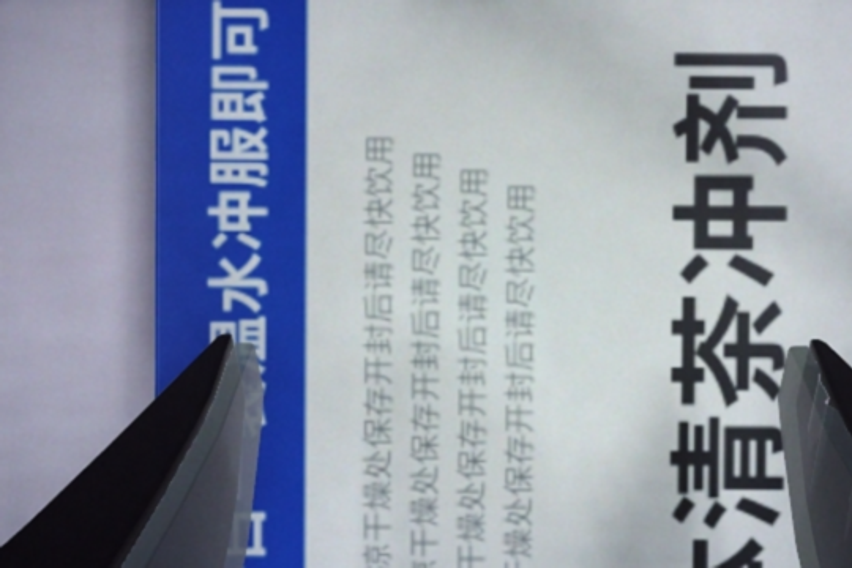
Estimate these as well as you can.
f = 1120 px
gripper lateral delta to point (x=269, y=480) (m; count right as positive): -0.032
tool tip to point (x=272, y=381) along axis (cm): 1.5
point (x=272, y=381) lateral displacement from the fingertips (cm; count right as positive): -3.1
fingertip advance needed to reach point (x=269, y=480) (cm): 0.7
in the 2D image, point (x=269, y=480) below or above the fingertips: below
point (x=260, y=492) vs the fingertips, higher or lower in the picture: lower
